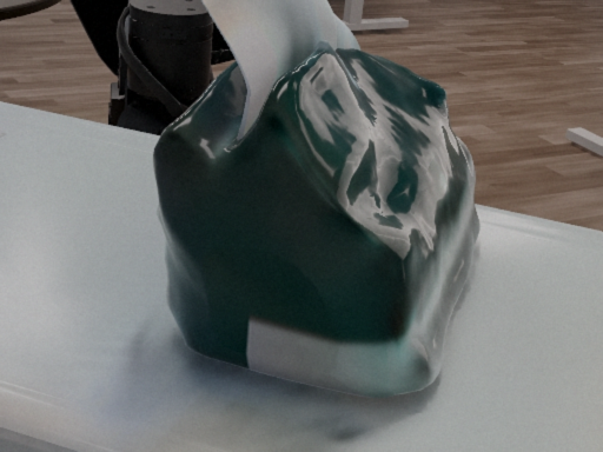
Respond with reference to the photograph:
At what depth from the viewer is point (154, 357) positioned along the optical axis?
34.4cm

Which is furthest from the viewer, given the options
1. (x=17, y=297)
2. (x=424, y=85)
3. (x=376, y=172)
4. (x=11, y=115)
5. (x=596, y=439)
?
(x=11, y=115)

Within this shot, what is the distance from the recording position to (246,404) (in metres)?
0.324

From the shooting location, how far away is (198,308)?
32.8 cm

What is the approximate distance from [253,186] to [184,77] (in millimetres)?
403

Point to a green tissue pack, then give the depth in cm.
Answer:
[353,211], 31.2 cm

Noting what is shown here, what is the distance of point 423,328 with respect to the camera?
1.120 ft

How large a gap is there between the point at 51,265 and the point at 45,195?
67 millimetres

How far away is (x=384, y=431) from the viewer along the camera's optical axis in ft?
1.041

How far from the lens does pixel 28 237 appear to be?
0.416 metres

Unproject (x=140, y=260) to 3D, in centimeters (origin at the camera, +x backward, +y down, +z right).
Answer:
(-40.6, 1.4, -6.4)

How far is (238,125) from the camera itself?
0.332 metres

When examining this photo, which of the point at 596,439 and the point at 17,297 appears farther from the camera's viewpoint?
the point at 17,297

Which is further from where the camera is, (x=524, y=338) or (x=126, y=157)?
(x=126, y=157)

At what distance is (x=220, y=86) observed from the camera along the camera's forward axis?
337 mm

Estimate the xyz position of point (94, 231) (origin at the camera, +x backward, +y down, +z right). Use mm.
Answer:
(-427, 2, -86)

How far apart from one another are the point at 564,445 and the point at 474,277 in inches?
4.41

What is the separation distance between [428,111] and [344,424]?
15.2cm
